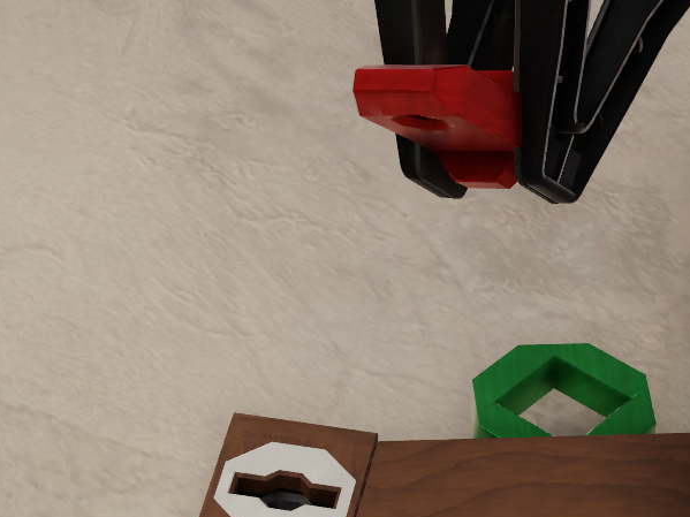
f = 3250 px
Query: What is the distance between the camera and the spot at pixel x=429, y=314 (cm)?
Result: ~63.6cm
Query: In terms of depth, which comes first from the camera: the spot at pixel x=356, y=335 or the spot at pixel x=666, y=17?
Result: the spot at pixel x=666, y=17
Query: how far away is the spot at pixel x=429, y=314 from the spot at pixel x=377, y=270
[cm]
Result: ~1.7cm
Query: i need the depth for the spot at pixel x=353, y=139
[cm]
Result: ~68.0cm
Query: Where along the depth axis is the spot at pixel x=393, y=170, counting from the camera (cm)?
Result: ~67.2cm
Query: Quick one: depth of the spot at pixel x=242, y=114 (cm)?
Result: ~68.6cm
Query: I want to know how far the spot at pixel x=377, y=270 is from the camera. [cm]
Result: ~64.6cm
